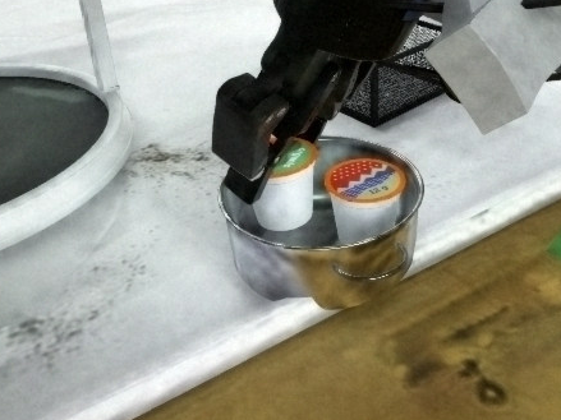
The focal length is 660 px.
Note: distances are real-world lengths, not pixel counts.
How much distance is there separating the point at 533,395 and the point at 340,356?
0.322 feet

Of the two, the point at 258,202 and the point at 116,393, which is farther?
the point at 258,202

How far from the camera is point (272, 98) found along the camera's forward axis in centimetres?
30.1

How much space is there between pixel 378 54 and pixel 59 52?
1.785ft

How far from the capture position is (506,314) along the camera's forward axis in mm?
370

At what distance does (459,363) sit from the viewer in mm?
345

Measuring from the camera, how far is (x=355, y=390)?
0.34 meters

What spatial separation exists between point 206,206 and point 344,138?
0.11 meters

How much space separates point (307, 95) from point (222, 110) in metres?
0.05

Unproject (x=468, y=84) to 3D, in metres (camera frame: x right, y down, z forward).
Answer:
(0.069, -0.046, 0.237)

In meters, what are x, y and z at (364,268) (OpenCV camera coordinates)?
(0.046, 0.032, 0.360)

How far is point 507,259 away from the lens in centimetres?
40.7

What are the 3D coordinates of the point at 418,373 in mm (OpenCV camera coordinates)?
(71, 83, 342)

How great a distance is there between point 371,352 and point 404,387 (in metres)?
0.03

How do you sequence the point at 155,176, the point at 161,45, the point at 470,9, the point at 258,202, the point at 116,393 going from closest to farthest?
the point at 470,9, the point at 116,393, the point at 258,202, the point at 155,176, the point at 161,45

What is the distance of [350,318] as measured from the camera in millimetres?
378

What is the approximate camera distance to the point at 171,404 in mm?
341

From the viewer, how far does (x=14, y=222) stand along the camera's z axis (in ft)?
1.45

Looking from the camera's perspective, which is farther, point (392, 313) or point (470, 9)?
point (392, 313)

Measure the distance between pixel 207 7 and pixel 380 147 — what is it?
1.681 feet

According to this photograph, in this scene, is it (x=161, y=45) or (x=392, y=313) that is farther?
(x=161, y=45)

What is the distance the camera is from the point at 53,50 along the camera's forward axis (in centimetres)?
75.5

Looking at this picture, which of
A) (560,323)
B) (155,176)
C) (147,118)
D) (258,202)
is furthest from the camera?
(147,118)
